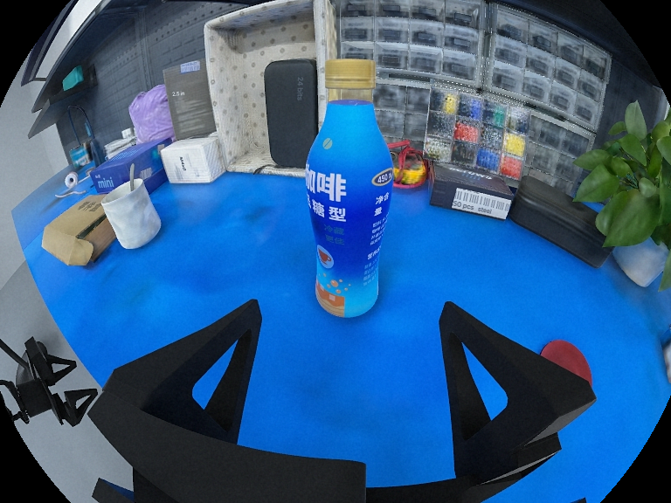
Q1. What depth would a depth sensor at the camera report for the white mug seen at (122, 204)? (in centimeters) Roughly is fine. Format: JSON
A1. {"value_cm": 27}

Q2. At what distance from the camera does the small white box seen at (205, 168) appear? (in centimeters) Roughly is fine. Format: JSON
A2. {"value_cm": 46}

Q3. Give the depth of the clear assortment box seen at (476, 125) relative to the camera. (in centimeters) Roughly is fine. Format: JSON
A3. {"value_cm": 34}

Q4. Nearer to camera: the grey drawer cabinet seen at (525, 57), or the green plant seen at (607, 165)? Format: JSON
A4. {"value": "green plant"}

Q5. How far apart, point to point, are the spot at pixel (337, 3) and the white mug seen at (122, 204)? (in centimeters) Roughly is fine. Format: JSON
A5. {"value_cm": 49}

